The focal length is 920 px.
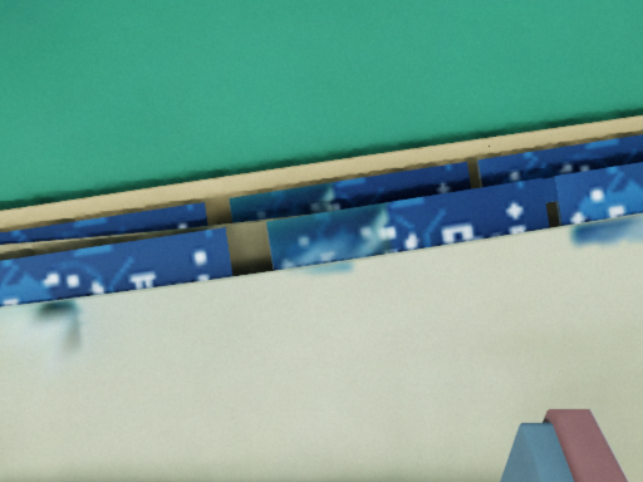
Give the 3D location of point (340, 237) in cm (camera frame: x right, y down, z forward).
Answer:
(0.3, 0.0, 15.5)

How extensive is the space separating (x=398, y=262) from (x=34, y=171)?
0.13 metres

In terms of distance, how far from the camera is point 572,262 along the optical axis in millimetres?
156

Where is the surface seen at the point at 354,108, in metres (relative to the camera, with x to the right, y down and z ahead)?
(0.009, -0.036, 0.253)

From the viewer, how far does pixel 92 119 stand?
0.799 feet

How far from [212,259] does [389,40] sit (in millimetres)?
123

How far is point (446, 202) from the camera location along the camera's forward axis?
158mm

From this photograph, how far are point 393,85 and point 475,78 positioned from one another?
0.073 feet

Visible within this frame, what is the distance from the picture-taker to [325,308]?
0.15 m

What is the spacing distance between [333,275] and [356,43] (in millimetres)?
119

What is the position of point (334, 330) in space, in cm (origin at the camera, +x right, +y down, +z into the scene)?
(0.2, 1.5, 15.1)

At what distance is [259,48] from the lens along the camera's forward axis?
25.0 cm

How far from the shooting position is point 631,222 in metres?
0.16

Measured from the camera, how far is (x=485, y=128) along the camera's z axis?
0.845 ft

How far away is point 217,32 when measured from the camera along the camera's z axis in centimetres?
24.9

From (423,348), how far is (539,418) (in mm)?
22

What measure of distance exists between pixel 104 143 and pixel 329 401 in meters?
0.12

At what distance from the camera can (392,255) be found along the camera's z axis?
0.501ft
